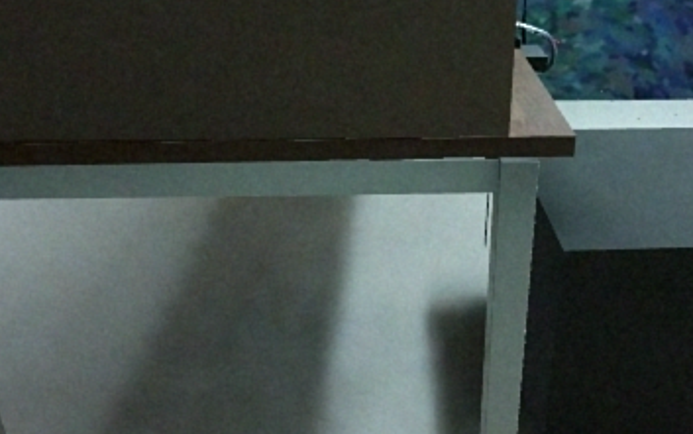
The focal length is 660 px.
Which has more distance from the camera: pixel (525, 183) or pixel (601, 427)?
Answer:
pixel (601, 427)
Of pixel (222, 411) and pixel (572, 376), which has the smaller depth?
Answer:
pixel (572, 376)
Is pixel (646, 403) more in the foreground than pixel (118, 71)? Yes or no?
Answer:
No
does pixel (236, 22) sit further than 40 centimetres away from the lens
Yes or no?
Answer:
Yes
Distance from pixel (118, 71) to pixel (222, 411), in cm?
Answer:
89.1
